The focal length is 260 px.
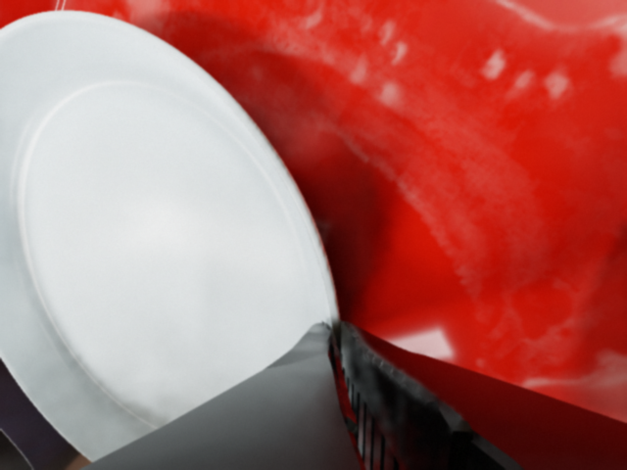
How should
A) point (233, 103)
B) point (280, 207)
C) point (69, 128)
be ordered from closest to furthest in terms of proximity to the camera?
point (233, 103), point (280, 207), point (69, 128)

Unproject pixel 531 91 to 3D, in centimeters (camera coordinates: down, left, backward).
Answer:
(-3.1, -4.7, -5.6)

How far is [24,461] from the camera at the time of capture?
0.265 meters

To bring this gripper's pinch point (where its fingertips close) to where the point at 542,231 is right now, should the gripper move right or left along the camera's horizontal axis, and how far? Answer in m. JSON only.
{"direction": "right", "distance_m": 0.049}

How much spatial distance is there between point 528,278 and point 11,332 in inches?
8.84

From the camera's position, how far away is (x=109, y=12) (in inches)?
3.74

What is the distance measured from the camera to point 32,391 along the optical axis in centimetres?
13.3

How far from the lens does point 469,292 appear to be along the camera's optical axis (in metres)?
0.072

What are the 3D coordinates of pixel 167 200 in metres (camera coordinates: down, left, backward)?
(-0.013, 0.055, -0.098)

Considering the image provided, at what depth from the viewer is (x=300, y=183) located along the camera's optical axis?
0.274ft

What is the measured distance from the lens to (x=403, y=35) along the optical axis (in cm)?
6.3

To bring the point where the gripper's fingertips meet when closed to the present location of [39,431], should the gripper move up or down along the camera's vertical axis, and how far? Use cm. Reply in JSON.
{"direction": "down", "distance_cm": 9.1}

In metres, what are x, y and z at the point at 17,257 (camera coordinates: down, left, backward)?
(0.011, 0.153, -0.135)

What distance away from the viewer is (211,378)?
113mm

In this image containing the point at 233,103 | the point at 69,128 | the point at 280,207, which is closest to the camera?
the point at 233,103

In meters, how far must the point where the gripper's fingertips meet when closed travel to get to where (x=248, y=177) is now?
0.058

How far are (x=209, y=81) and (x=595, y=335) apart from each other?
0.111 m

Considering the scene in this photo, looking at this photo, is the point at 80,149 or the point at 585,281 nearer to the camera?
the point at 585,281

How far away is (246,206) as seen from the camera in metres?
0.088

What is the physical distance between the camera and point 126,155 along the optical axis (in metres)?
0.099

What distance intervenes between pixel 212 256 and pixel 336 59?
0.075 metres

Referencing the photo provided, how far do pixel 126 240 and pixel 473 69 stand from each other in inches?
5.19

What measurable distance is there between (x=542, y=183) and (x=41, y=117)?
17.5 centimetres

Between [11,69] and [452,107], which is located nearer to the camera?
[452,107]

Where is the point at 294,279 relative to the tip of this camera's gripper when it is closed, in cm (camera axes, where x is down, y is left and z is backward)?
(-1.8, 1.2, -0.5)

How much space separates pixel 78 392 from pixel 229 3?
194 millimetres

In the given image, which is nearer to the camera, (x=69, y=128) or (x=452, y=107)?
(x=452, y=107)
